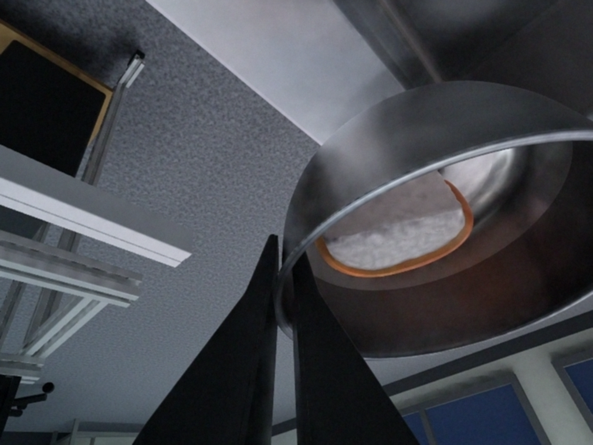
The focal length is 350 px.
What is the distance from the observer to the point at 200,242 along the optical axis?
125.4cm

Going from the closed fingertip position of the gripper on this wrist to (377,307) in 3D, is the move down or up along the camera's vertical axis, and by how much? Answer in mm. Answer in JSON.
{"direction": "down", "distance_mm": 31}

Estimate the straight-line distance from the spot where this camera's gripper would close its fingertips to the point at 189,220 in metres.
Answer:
1.092

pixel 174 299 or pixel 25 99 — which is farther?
pixel 174 299

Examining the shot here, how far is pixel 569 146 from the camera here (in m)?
0.117

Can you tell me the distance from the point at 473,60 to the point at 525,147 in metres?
0.128

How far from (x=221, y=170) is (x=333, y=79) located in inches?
35.08

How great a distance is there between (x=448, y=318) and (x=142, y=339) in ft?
6.271

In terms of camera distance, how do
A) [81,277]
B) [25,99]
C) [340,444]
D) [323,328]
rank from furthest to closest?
[25,99], [81,277], [323,328], [340,444]

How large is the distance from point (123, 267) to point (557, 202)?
1393 millimetres

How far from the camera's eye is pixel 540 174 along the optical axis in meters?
0.137

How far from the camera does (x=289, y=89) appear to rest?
158mm

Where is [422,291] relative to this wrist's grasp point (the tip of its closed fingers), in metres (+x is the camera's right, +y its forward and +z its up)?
(0.064, 0.048, -0.025)

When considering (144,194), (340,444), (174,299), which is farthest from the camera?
(174,299)

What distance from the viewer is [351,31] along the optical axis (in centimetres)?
14.3

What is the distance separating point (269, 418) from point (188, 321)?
173.4 centimetres

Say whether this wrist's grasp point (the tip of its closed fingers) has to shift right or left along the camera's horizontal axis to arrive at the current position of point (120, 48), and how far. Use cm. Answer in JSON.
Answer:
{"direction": "left", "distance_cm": 36.0}

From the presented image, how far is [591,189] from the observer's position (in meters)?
0.119

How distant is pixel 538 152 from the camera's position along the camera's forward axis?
0.430ft

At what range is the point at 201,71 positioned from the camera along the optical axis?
2.586 ft

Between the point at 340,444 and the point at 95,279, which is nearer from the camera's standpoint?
the point at 340,444

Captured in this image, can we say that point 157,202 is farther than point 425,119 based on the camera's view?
Yes

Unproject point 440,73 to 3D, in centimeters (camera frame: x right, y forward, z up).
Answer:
(9.5, 23.1, 9.8)

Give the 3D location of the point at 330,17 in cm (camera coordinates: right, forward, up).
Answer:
(1.3, 13.7, 8.0)

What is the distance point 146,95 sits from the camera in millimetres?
813

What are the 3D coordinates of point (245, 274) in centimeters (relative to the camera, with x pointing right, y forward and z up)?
(-20.9, 145.5, -21.5)

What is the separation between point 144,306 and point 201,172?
82.9cm
